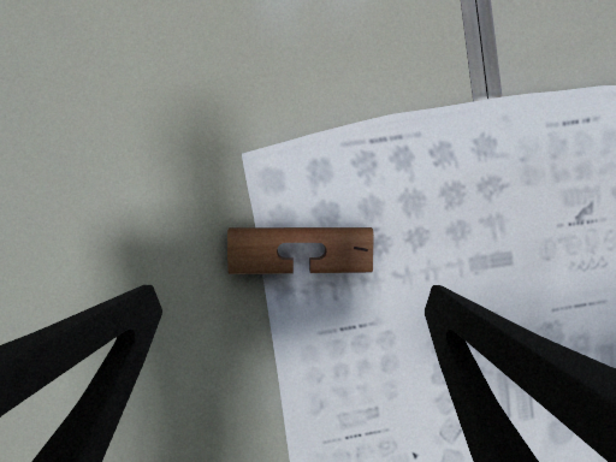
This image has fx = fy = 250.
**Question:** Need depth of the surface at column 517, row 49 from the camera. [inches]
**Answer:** approximately 6.7 in

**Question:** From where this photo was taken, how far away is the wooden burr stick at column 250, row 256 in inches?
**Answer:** approximately 6.0 in

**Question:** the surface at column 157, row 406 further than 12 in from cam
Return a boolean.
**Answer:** false

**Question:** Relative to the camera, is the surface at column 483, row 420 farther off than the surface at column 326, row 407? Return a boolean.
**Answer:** false

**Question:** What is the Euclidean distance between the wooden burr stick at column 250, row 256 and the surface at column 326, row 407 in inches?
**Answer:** approximately 4.5 in

